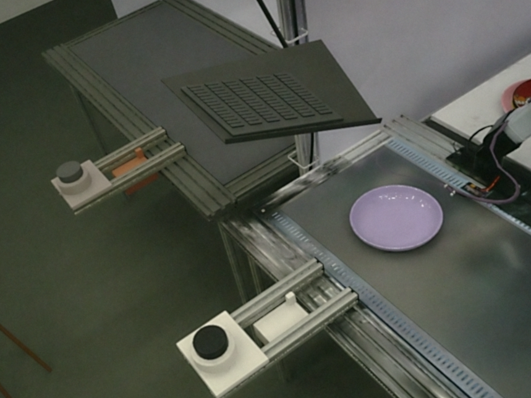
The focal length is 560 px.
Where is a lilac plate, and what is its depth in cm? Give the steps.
Pixel: (422, 215)
Opposite edges: (350, 218), (442, 218)
Apparent size = 442 − 350 = 92 px
True size ≈ 20.0 cm
Distance = focal length × true size / apparent size = 560 × 20.0 / 92 = 121.7 cm
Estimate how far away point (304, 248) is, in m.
1.27
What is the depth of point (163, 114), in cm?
172.3
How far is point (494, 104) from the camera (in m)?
1.49
